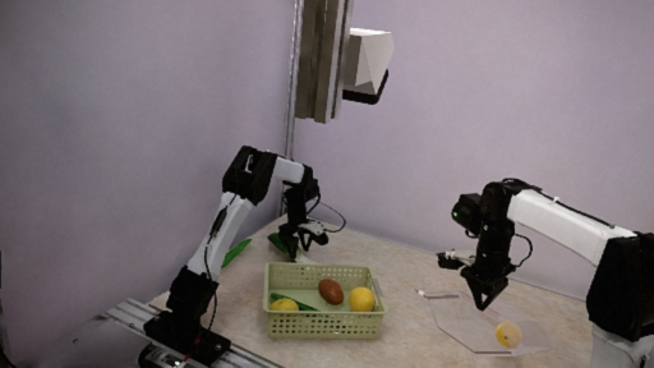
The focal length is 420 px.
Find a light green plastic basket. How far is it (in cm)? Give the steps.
Pixel: (360, 329)
Edge pixels: (263, 300), (384, 300)
Size in pixels = 384 - 263 = 121 px
Real size ≈ 29.6 cm
Distance from the camera = focal length * real size / size in pixels = 420 * 29.6 / 121 = 102.7 cm
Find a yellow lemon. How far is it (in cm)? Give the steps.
Pixel: (364, 302)
Edge pixels: (349, 299), (374, 299)
Size in pixels = 374 - 349 = 25 px
Real size ≈ 6.6 cm
Distance from the camera = focal length * real size / size in pixels = 420 * 6.6 / 25 = 110.9 cm
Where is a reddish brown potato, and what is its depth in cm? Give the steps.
Pixel: (326, 290)
Edge pixels: (320, 281), (342, 302)
Size in pixels = sqrt((342 - 320)^2 + (302 - 281)^2) = 30 px
Real size ≈ 8.2 cm
Distance from the camera = focal length * real size / size in pixels = 420 * 8.2 / 30 = 114.8 cm
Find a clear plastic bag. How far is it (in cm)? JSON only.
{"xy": [466, 325], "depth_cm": 102.4}
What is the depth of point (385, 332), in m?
1.057
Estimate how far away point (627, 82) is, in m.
1.129
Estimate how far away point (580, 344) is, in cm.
109.8
